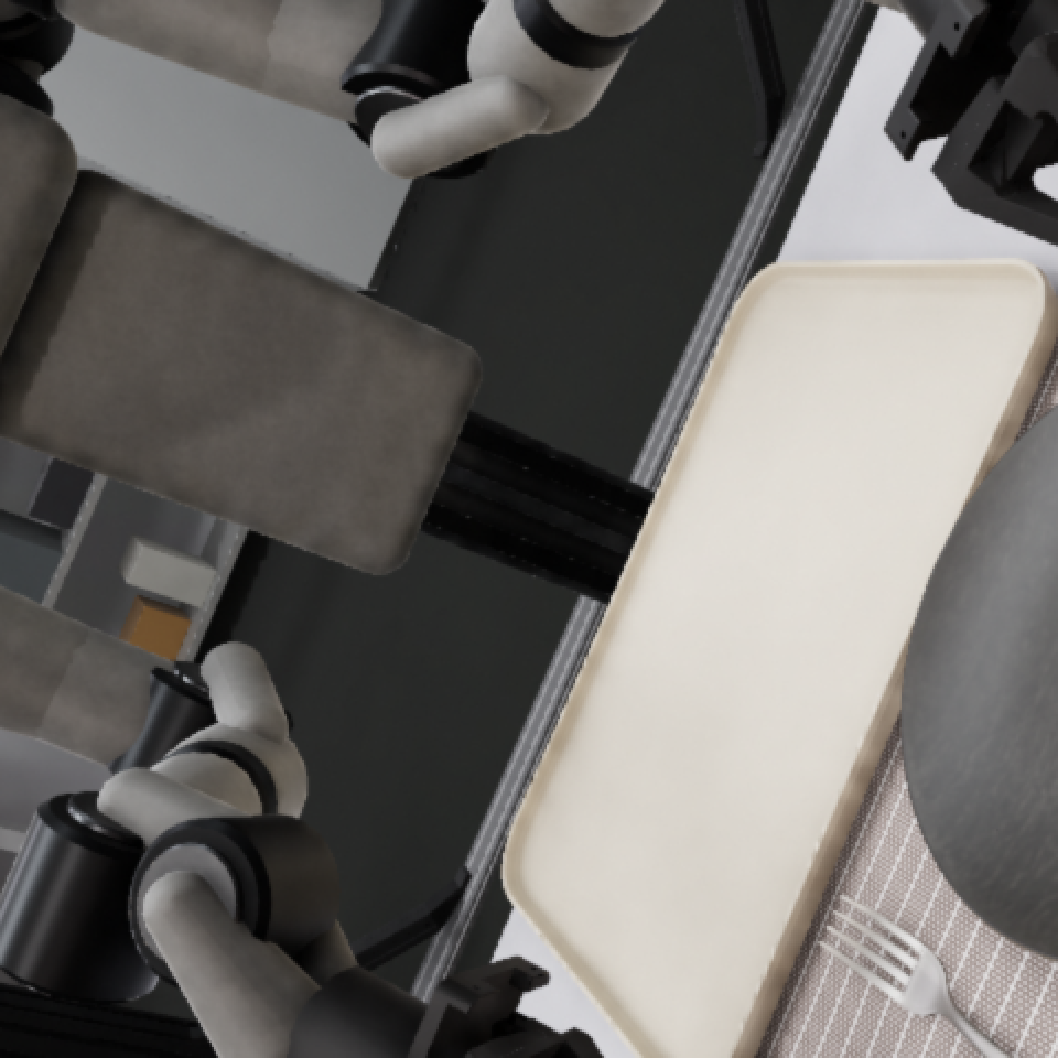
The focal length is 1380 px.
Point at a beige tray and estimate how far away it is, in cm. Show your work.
Pixel: (810, 505)
Edge pixels: (601, 1015), (920, 260)
Apparent size = √((920 - 601)² + (1015 - 260)²) = 820 px
True size ≈ 38.9 cm
Distance from the camera = focal length · true size / apparent size = 1380 · 38.9 / 820 = 65.5 cm
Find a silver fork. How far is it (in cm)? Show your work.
Pixel: (926, 968)
Edge pixels: (903, 1007), (939, 958)
Apparent size = √((939 - 903)² + (1007 - 958)²) = 61 px
True size ≈ 2.3 cm
Distance from the camera = focal length · true size / apparent size = 1380 · 2.3 / 61 = 52.0 cm
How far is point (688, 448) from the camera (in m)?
0.785
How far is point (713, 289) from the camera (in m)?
2.239
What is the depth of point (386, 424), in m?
0.908
